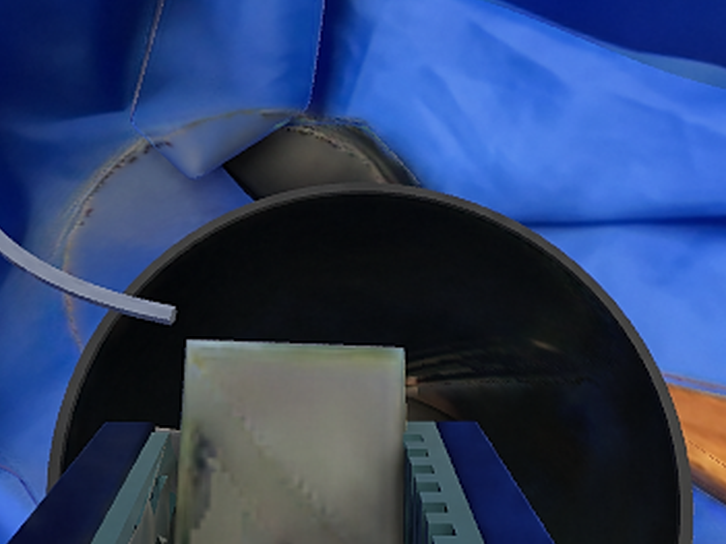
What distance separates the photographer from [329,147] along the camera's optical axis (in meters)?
0.293

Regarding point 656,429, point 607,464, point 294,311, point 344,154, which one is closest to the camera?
point 656,429

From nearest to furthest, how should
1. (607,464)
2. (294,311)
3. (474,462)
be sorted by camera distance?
(474,462)
(607,464)
(294,311)

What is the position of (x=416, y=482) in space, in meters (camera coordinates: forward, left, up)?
(0.076, -0.005, -0.020)

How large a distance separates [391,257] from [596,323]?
0.160ft

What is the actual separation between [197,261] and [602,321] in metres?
0.080

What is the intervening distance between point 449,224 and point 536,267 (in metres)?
0.020

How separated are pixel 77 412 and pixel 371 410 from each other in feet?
0.245

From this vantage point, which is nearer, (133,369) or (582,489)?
(133,369)

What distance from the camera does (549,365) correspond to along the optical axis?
182 millimetres

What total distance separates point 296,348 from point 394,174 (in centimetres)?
20.5

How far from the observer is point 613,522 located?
0.166 m

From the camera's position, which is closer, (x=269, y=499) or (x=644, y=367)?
(x=269, y=499)

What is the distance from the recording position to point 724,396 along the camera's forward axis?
0.828 ft

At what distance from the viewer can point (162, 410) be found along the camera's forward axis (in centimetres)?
18.2

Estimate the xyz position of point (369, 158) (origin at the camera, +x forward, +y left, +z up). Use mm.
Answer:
(291, -2, 42)

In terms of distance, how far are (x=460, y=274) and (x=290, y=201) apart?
44mm

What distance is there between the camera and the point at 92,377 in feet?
0.474

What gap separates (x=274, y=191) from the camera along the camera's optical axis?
0.931ft

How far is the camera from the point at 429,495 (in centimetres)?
7.3

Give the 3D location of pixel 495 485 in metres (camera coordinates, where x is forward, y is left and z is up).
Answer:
(0.076, -0.012, -0.020)

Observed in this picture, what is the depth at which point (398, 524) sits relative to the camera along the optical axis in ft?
0.285

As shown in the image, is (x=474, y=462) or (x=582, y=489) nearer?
(x=474, y=462)
